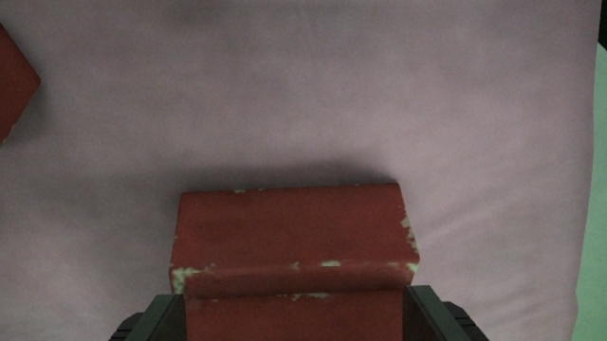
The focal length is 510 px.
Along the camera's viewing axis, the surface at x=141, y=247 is 29.7 cm out.
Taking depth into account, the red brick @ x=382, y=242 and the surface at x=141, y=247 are 14.3 cm apart.
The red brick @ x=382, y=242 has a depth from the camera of 23.8 cm.
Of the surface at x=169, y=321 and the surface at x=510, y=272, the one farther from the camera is the surface at x=510, y=272.
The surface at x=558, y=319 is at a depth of 36.9 cm.
